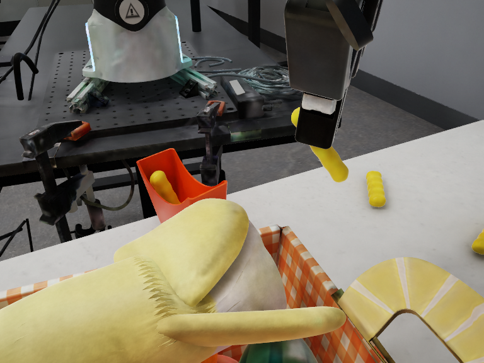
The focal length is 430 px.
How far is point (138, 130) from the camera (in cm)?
65.0
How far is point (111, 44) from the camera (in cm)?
67.5
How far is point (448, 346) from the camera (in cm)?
14.9
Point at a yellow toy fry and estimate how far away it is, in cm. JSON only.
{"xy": [340, 174], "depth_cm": 26.6}
